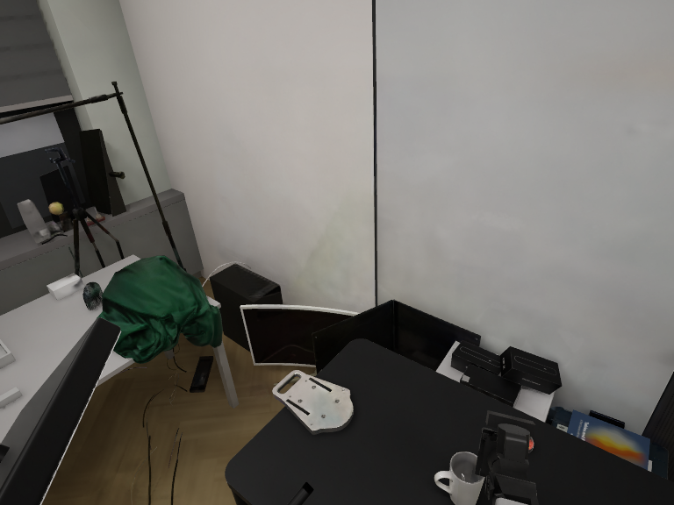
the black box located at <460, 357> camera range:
1.7 m
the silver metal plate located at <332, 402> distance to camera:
1.3 m
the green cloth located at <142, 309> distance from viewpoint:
1.7 m
